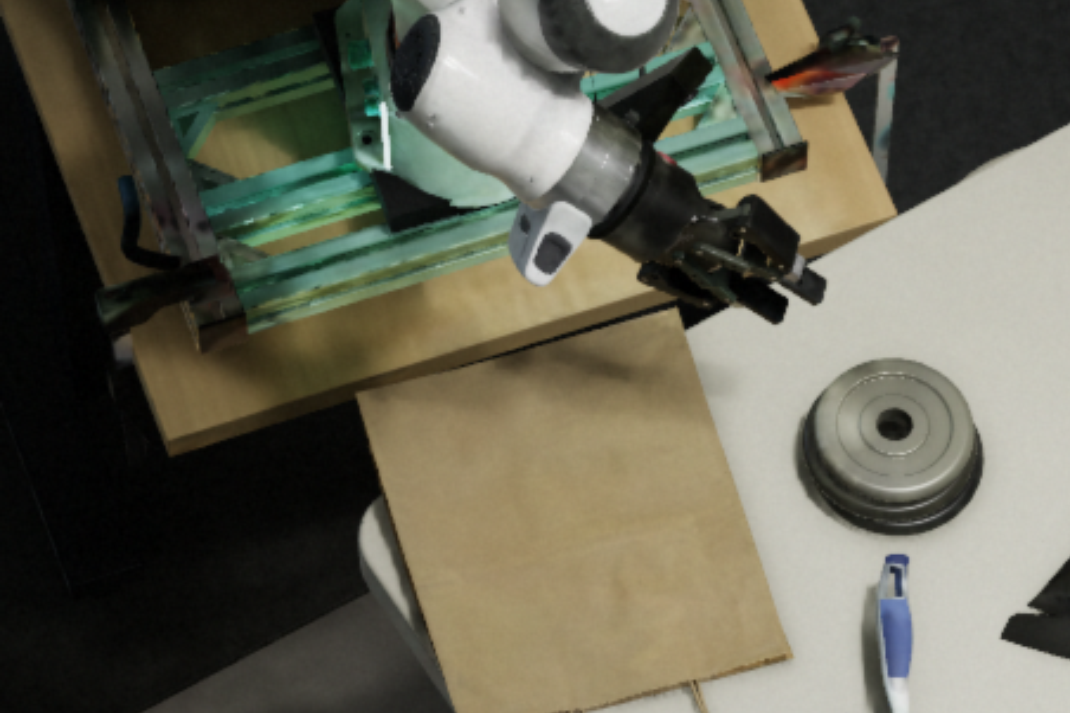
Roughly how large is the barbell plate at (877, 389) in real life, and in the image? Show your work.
Physical size ≈ 11.8 cm
Edges: (814, 429), (972, 429)
Size in the image = 972 - 814 = 158 px
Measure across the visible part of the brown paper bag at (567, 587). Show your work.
Physical size ≈ 25.4 cm
Edges: (428, 634), (750, 526)
Size in the image = sqrt((750 - 428)^2 + (634 - 526)^2) = 340 px
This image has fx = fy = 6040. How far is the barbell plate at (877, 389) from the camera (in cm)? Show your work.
Distance from the camera = focal length * physical size / size in the image = 6040 * 11.8 / 158 = 451.1 cm
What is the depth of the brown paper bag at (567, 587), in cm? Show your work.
Distance from the camera = focal length * physical size / size in the image = 6040 * 25.4 / 340 = 451.2 cm
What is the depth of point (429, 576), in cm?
446.2
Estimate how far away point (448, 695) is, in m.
4.457
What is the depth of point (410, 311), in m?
4.761
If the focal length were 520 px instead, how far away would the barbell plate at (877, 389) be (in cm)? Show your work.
Distance from the camera = focal length * physical size / size in the image = 520 * 11.8 / 158 = 38.8 cm
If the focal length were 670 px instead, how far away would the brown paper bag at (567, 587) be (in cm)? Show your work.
Distance from the camera = focal length * physical size / size in the image = 670 * 25.4 / 340 = 50.1 cm
